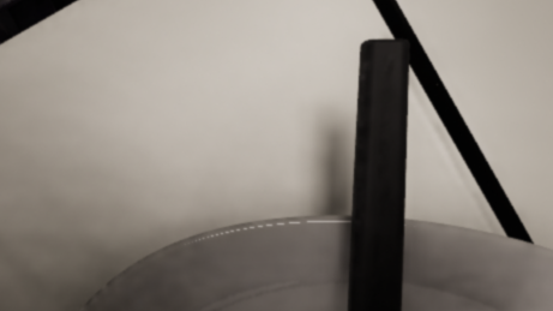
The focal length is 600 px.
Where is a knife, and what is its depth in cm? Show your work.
Pixel: (378, 273)
Endpoints: (350, 259), (403, 261)
Size in pixels = sqrt((403 - 350)^2 + (261 - 259)^2) = 53 px
True size ≈ 1.3 cm
Depth = focal length * true size / size in pixels = 600 * 1.3 / 53 = 14.7 cm
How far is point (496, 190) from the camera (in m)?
0.203
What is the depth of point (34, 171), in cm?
20.1
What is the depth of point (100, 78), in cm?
20.1
